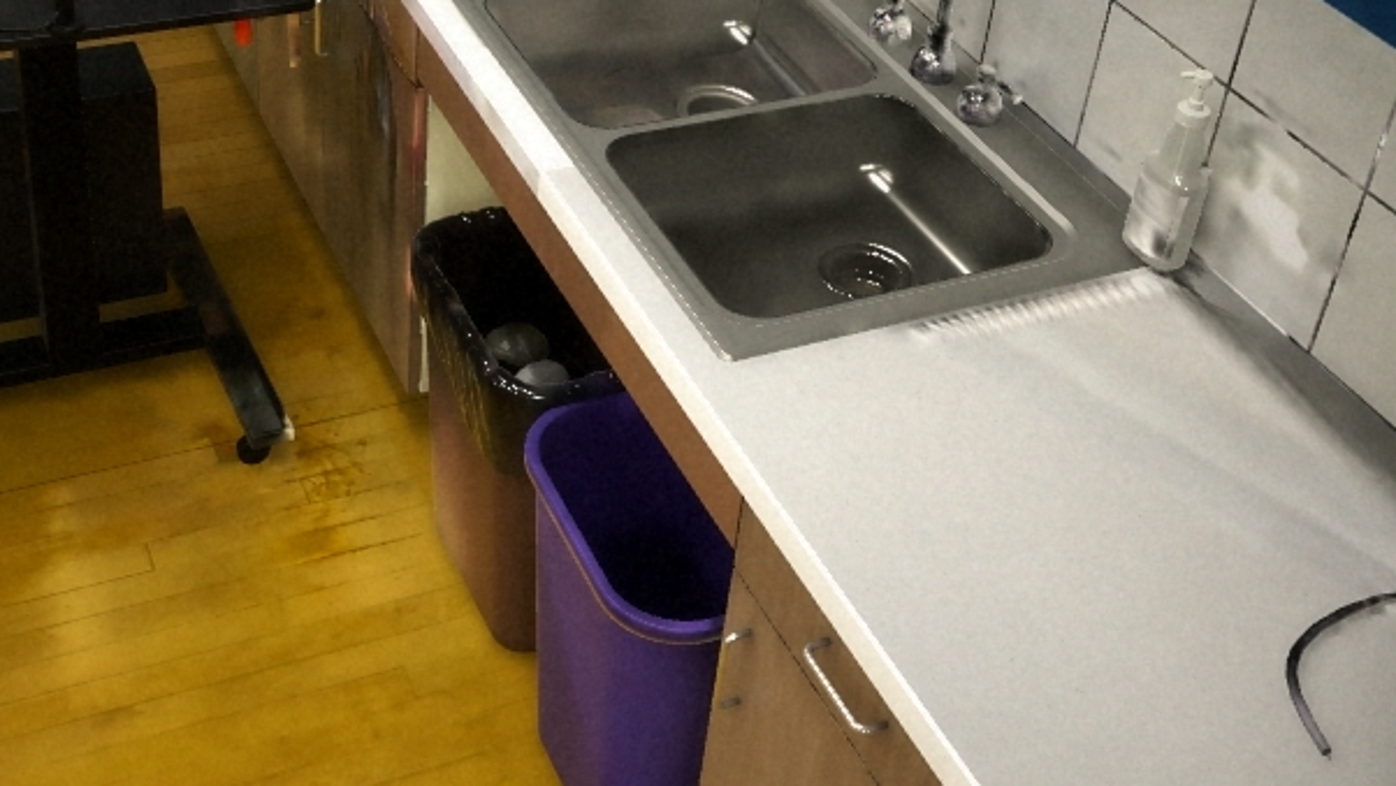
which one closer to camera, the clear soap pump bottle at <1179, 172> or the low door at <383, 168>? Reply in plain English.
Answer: Measured from the camera, the closer of the clear soap pump bottle at <1179, 172> and the low door at <383, 168> is the clear soap pump bottle.
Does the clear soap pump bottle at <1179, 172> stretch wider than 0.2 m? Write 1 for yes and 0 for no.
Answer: 0
